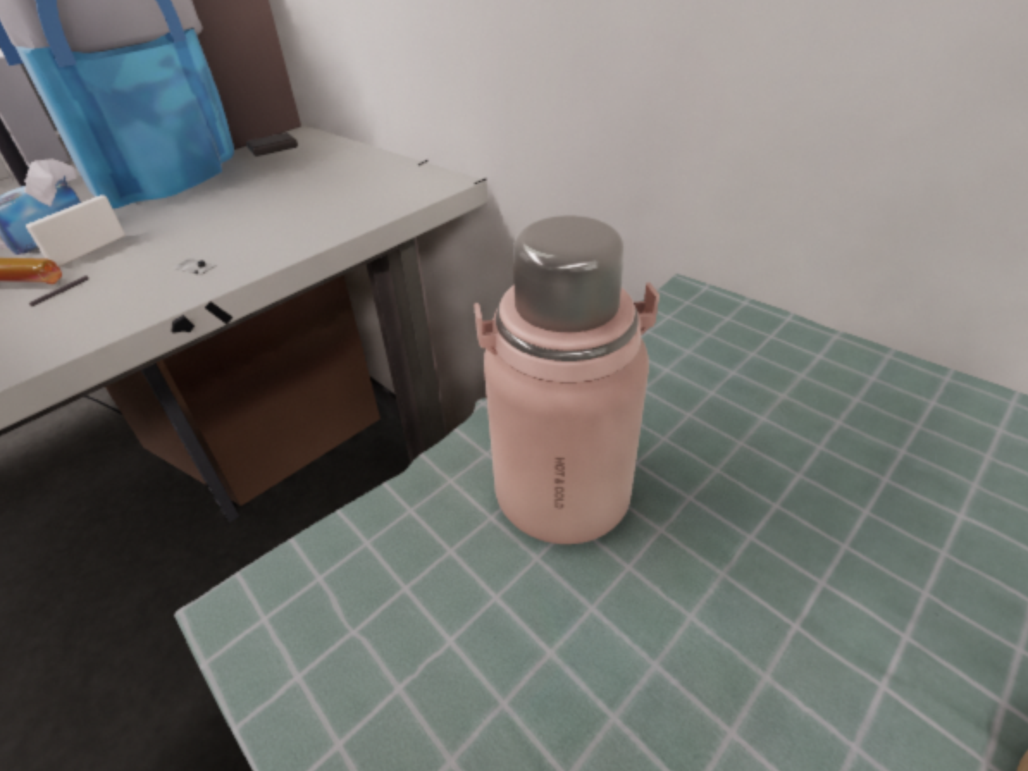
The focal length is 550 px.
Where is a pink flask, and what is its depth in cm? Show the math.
Position in the image: (550, 484)
Edge pixels: (489, 416), (642, 412)
Apparent size = sqrt((642 - 489)**2 + (416 - 412)**2) = 153 px
Actual size ~ 9.7 cm
Depth = focal length * actual size / apparent size = 550 * 9.7 / 153 = 34.9 cm
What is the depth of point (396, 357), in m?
1.071
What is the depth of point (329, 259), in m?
0.705
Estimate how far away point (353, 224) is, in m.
0.754
